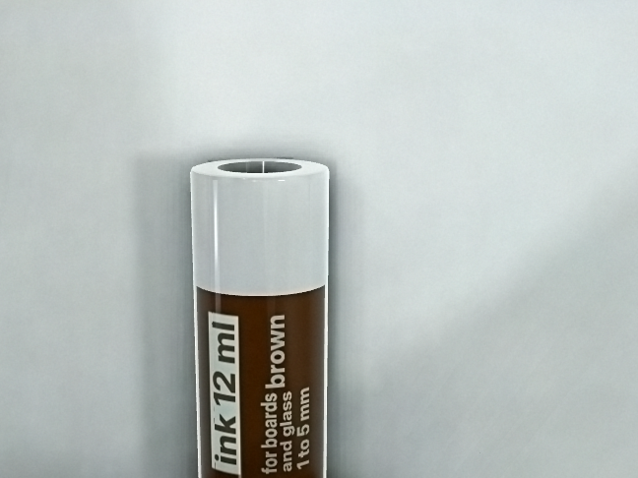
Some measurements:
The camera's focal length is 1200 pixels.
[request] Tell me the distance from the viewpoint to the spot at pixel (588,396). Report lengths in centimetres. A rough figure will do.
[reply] 17 centimetres
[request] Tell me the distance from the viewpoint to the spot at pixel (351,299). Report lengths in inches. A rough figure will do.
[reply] 7 inches
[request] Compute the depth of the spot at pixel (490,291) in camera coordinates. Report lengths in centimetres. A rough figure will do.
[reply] 17 centimetres
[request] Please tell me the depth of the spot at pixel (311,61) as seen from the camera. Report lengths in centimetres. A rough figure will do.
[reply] 16 centimetres
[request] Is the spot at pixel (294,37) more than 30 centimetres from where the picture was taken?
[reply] no
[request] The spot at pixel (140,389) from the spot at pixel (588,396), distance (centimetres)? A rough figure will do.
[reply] 6 centimetres
